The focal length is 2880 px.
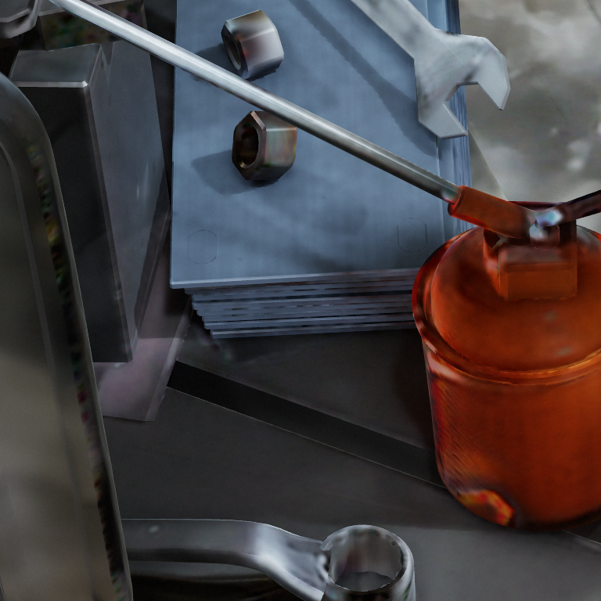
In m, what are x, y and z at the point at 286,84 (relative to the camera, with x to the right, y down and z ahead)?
(-0.005, -0.078, 1.041)

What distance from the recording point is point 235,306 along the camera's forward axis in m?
0.986

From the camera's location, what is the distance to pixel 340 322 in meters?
0.993

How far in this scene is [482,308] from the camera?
88.2 cm

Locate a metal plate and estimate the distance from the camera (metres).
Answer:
(276, 310), 0.989 metres

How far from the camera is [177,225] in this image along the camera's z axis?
994 millimetres

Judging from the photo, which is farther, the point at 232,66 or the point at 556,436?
the point at 232,66

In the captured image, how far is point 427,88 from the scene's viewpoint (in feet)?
3.328

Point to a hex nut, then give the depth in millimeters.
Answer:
(254, 144), 1005 millimeters

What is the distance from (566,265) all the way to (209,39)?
23.8cm

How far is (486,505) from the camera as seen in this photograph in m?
0.927

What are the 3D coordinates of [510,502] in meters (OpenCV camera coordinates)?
(0.067, 0.064, 0.920)

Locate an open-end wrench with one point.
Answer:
(446,57)

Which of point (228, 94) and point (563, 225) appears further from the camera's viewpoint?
point (228, 94)

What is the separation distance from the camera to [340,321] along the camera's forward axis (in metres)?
0.992

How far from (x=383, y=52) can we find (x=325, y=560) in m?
0.231

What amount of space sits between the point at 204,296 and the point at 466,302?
130 millimetres

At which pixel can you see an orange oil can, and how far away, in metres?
[494,369], 0.880 metres

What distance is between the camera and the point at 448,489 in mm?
941

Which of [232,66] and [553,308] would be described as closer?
[553,308]
